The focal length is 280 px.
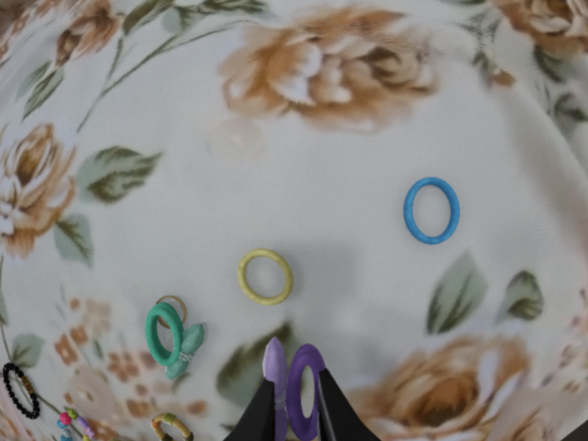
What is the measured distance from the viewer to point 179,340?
5.38 inches

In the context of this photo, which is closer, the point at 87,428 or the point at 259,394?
the point at 259,394

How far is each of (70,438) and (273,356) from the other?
0.254 meters

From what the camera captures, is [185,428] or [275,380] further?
[185,428]

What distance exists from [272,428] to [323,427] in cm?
1.7

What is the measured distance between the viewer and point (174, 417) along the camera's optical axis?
0.141 meters

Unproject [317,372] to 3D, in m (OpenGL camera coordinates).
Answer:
(0.008, -0.050, -0.082)

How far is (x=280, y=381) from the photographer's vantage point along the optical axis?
84 millimetres

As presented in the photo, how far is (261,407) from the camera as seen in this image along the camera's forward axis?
2.55 inches

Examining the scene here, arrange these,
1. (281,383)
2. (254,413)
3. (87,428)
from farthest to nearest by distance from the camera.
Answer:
(87,428) → (281,383) → (254,413)

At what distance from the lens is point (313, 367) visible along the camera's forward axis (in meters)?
0.082

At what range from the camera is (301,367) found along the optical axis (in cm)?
8.3

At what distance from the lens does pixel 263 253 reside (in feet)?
0.480

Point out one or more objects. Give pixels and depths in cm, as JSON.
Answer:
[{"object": "striped beige ring", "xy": [168, 416], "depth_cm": 13.9}, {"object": "colourful chunky bead bracelet", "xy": [63, 419], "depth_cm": 12.9}, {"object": "blue ring", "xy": [418, 185], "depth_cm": 15.0}, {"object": "purple hair tie", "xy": [309, 354], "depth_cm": 8.4}, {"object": "yellow hair tie", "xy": [243, 264], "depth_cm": 14.6}, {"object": "green bow hair tie", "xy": [191, 335], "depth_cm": 13.7}]

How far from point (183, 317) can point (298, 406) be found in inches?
3.63

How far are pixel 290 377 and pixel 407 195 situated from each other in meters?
0.118

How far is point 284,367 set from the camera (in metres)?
0.086

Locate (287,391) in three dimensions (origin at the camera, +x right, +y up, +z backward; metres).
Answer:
(-0.002, -0.059, -0.083)
